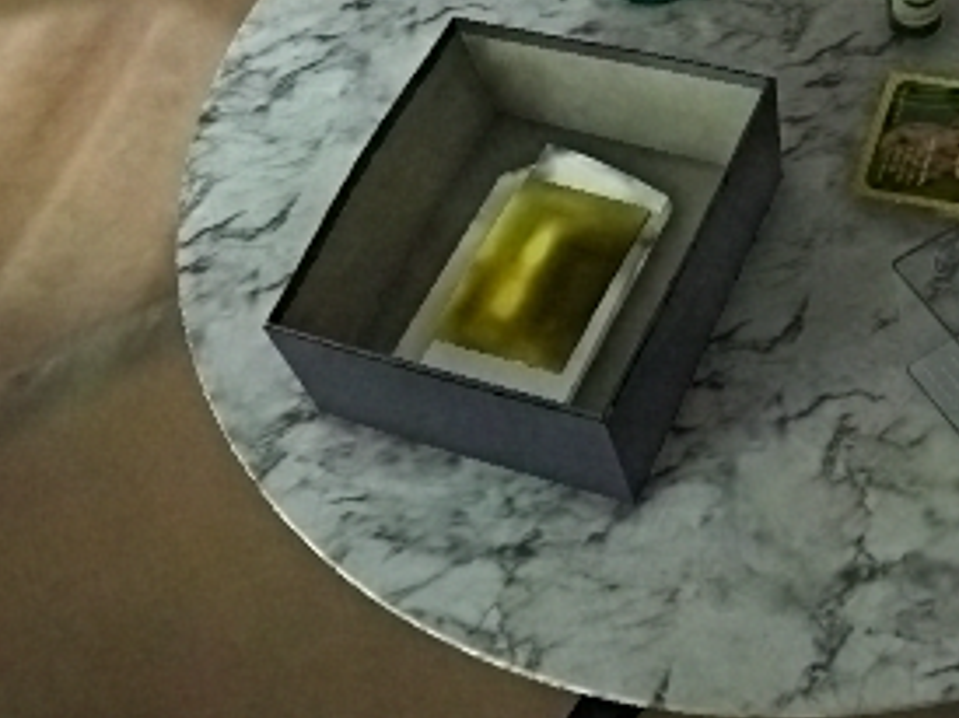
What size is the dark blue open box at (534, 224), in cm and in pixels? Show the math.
Physical size ≈ 33.1 cm
Endpoints: (435, 448), (615, 46)
Size in pixels = √((615 − 435)² + (448 − 46)²) = 440 px
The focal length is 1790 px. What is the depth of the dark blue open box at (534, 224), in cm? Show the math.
Distance from the camera = focal length × physical size / size in pixels = 1790 × 33.1 / 440 = 134.7 cm
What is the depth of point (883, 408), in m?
1.255
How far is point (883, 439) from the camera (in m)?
1.239
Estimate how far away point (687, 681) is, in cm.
114.4
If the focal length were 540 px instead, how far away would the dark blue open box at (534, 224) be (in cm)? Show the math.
Distance from the camera = focal length × physical size / size in pixels = 540 × 33.1 / 440 = 40.6 cm
